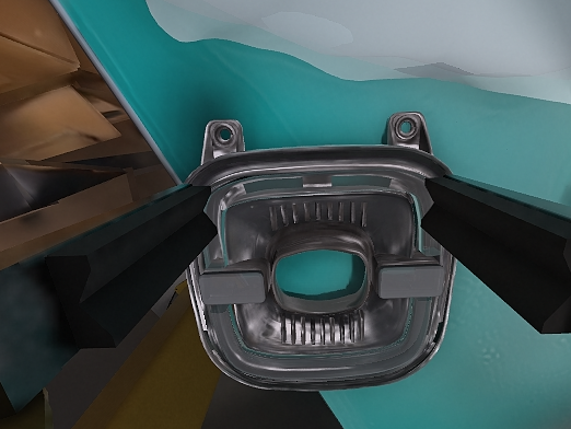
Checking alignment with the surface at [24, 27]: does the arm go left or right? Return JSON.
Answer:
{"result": "left"}
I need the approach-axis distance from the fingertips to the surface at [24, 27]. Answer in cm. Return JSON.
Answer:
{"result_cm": 26.1}
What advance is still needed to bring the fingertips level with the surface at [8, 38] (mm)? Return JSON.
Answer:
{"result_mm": 236}
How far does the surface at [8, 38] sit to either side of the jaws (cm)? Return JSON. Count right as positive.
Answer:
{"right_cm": -32.6}
